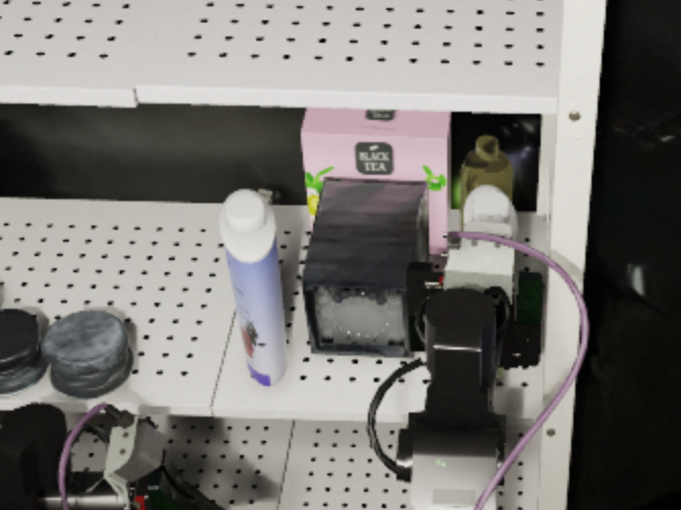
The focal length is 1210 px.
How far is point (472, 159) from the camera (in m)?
1.332
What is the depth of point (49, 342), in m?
1.239
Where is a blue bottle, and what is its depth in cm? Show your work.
Pixel: (259, 297)
Opposite edges: (244, 189), (262, 385)
Span in pixels = sqrt((262 - 244)**2 + (385 - 189)**2) = 197 px
Actual span ~ 21.0 cm
Distance from the camera = focal length * actual span / span in pixels = 1210 * 21.0 / 197 = 129.0 cm
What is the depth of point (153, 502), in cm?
114.7
